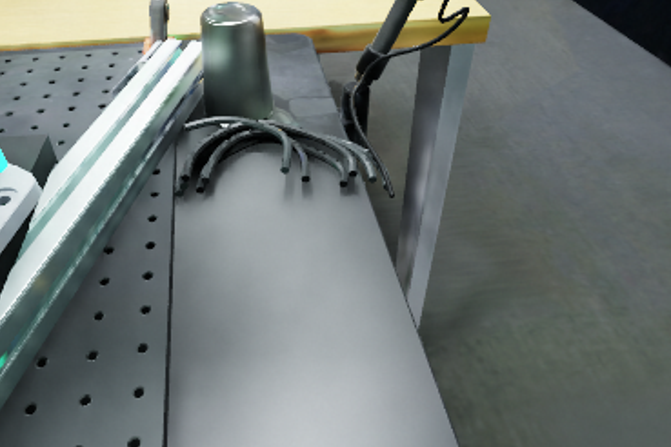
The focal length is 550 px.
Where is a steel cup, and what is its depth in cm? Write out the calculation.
Position in the image: (237, 73)
Edge pixels: (202, 62), (267, 59)
Span in the image = sqrt((267 - 202)**2 + (62 - 59)**2) = 65 px
True span ~ 5.3 cm
Depth = focal length * true span / span in the image = 550 * 5.3 / 65 = 44.8 cm
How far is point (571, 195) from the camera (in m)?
1.549
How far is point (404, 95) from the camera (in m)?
1.977
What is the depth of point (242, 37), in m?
0.434
